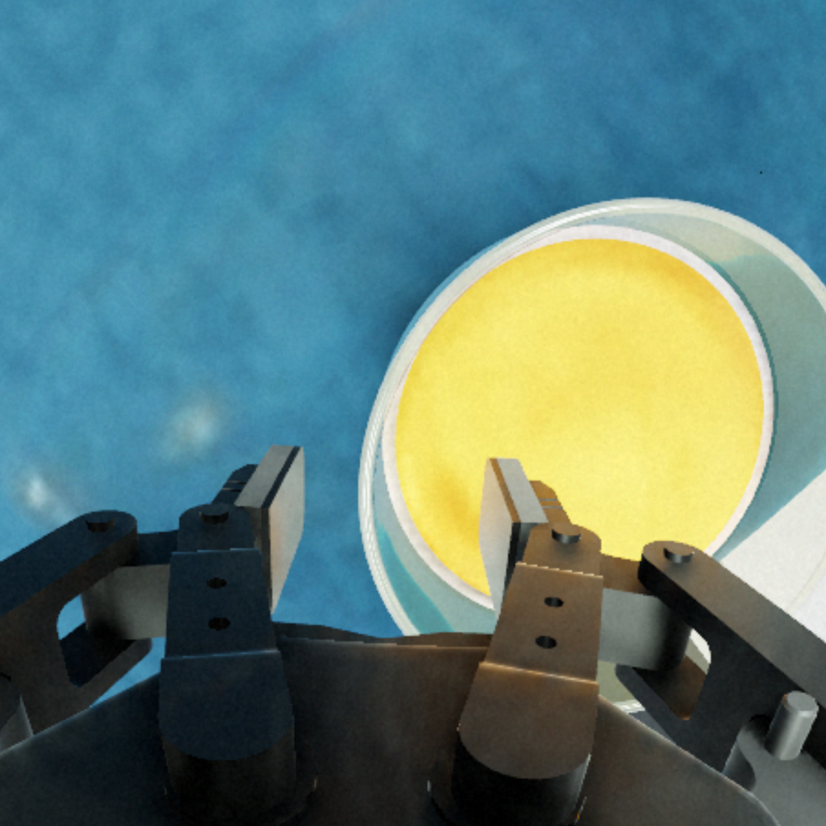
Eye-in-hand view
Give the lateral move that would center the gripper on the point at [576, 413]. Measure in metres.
Taken left-right from the claw, the point at [576, 413] is located 0.050 metres to the right.
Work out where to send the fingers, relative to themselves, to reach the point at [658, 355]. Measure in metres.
In the tool frame, the point at [658, 355] is offset from the fingertips by 0.073 metres to the right, 0.026 metres up and 0.040 metres forward.
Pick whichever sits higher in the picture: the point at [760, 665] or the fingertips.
In the picture, the fingertips appear higher than the point at [760, 665].
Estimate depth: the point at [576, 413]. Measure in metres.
The z-distance from the camera to the point at [576, 413] is 0.184 metres.
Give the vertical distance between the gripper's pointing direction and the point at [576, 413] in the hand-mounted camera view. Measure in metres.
Seen from the wrist camera, the point at [576, 413] sits off the gripper axis vertically, at 0.009 metres up.
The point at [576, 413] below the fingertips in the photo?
No.
